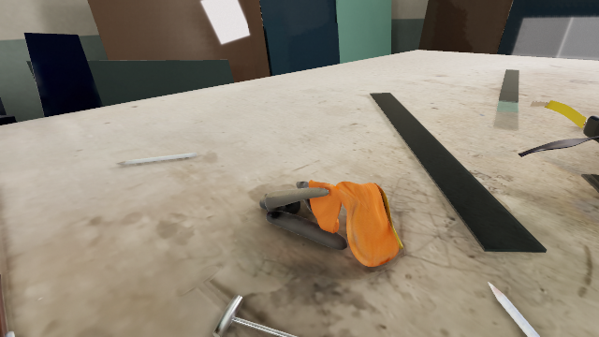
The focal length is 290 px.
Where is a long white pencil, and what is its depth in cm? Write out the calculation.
Location: (124, 163)
Opposite edges: (116, 163), (196, 154)
Size in the image = sqrt((196 - 116)^2 + (163 - 154)^2) = 81 px
Real size: about 14.5 cm
Depth = focal length * real size / size in the image = 290 * 14.5 / 81 = 51.9 cm
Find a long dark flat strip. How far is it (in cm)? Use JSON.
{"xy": [491, 217], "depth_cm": 36.9}
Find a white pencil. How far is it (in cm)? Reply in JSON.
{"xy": [504, 300], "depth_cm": 25.9}
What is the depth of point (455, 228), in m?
0.358
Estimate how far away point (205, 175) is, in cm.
49.9
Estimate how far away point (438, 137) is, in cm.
62.3
